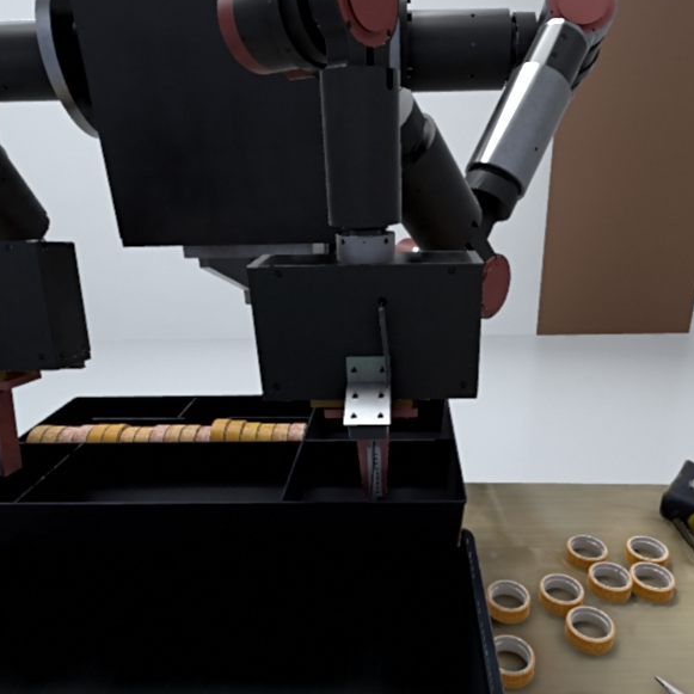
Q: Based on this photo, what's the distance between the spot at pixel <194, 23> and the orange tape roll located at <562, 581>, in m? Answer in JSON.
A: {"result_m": 0.643}
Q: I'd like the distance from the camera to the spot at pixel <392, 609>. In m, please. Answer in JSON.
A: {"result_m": 0.409}
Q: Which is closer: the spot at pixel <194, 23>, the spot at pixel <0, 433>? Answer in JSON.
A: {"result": "spot at pixel <0, 433>"}
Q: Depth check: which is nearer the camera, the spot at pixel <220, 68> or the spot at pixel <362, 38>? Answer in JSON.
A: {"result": "spot at pixel <362, 38>"}
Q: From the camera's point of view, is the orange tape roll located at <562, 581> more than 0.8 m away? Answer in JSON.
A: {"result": false}
